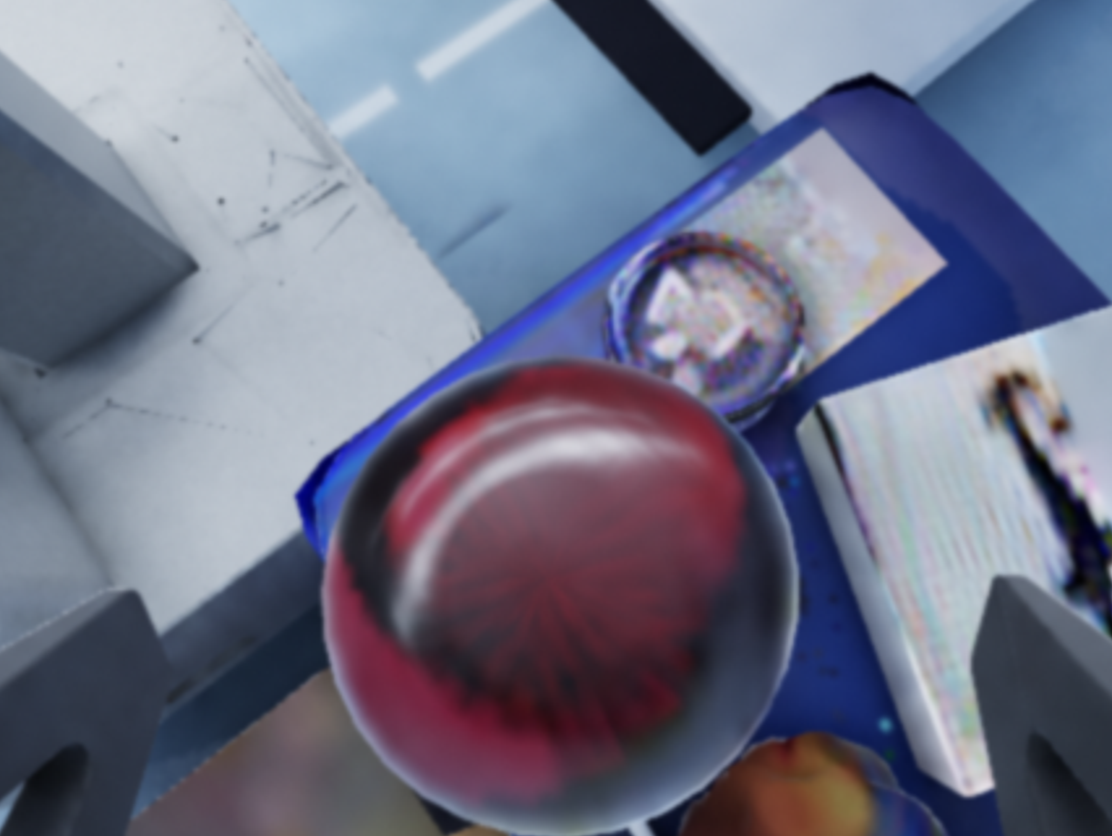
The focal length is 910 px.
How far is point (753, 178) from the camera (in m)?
0.351
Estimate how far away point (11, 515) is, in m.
0.511
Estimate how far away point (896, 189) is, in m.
0.351
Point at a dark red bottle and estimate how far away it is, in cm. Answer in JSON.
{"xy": [575, 576], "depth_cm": 11.7}
